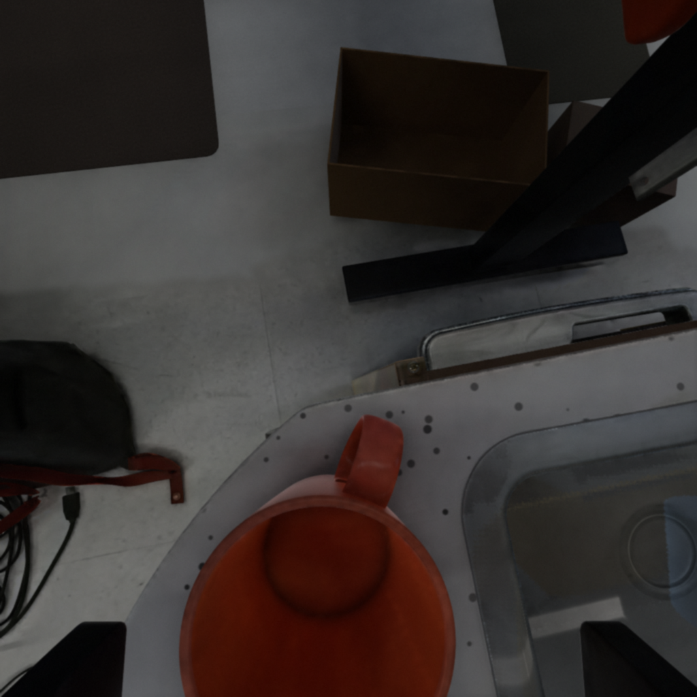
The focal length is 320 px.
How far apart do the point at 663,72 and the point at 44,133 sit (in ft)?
3.551

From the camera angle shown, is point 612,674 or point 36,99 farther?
point 36,99

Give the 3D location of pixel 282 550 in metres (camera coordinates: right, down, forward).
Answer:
(-0.021, 0.066, 0.103)

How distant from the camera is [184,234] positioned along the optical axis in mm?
703

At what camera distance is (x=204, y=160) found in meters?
0.723

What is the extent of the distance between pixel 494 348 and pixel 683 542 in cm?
14.8

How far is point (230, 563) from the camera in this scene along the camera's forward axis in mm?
80

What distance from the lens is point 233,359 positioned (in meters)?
0.676

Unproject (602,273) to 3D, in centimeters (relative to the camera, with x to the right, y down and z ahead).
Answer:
(57.9, -17.1, 72.1)

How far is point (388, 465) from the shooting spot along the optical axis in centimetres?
7.6

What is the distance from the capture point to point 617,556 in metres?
0.173

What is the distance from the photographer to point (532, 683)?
10.3 centimetres

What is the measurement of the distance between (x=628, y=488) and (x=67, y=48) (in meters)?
1.262

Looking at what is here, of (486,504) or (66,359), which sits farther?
(66,359)

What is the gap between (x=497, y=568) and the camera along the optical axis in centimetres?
10.7

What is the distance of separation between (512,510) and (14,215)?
1049mm

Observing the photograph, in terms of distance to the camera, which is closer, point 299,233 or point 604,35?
point 299,233
